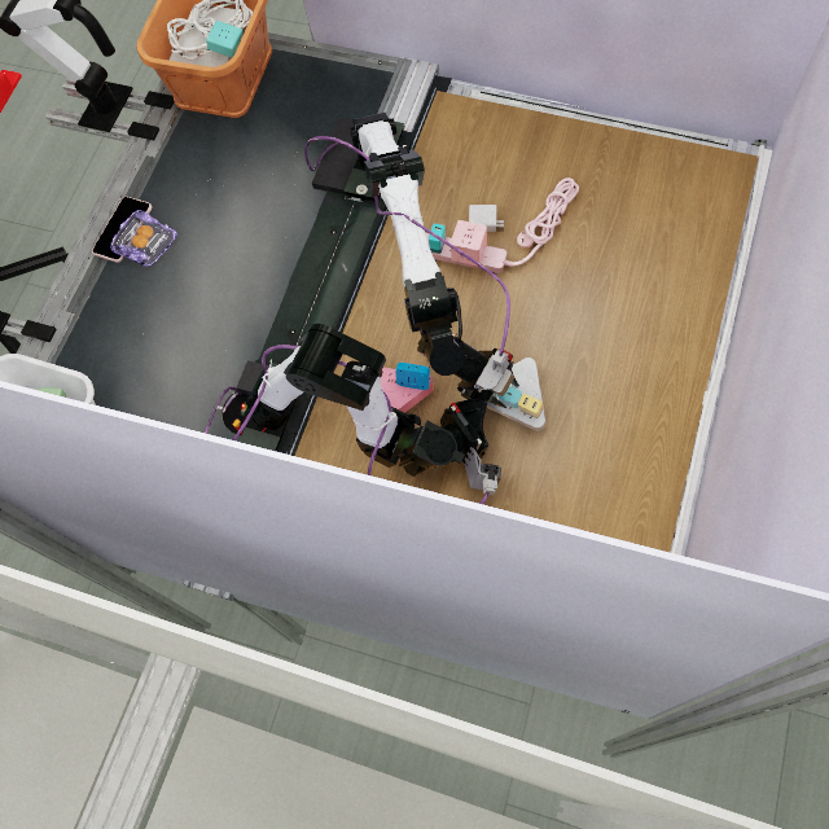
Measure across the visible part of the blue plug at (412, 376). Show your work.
True size: about 6.5 cm
Opposite edges: (395, 373), (429, 379)
Size in pixels = sqrt((429 - 395)^2 + (379 - 373)^2) = 35 px
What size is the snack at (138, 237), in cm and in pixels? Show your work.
True size: about 11.4 cm
Opposite edges: (120, 226), (164, 253)
Size in pixels = sqrt((164 - 120)^2 + (253 - 226)^2) = 52 px
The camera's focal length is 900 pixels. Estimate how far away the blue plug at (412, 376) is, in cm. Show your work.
Distance from the camera = focal length * true size / size in pixels = 900 * 6.5 / 35 = 167.1 cm
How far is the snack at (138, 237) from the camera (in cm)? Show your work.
Distance from the camera = focal length * true size / size in pixels = 900 * 11.4 / 52 = 197.3 cm
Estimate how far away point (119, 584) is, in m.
1.781
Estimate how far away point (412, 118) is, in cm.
197.8
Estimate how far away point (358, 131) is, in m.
1.766
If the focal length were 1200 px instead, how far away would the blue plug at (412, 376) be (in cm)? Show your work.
Distance from the camera = focal length * true size / size in pixels = 1200 * 6.5 / 35 = 222.9 cm
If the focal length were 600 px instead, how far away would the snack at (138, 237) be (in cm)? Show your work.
Distance from the camera = focal length * true size / size in pixels = 600 * 11.4 / 52 = 131.5 cm
